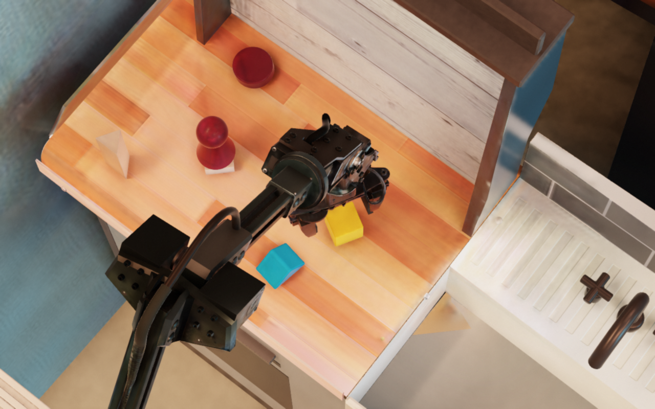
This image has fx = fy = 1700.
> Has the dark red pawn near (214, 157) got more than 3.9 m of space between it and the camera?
no
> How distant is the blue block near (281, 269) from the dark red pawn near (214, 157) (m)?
0.13
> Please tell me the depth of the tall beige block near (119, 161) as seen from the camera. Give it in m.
1.64
